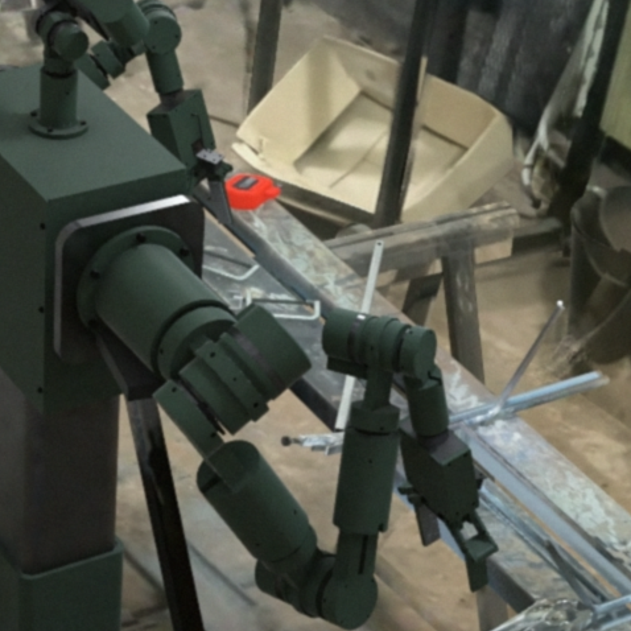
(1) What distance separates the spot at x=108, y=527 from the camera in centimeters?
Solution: 315 cm
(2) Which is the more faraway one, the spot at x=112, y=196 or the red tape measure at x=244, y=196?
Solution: The red tape measure at x=244, y=196
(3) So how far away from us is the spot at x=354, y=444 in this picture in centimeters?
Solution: 276 cm
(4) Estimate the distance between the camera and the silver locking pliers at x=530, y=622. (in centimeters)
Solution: 298 cm
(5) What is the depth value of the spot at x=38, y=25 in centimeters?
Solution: 282 cm
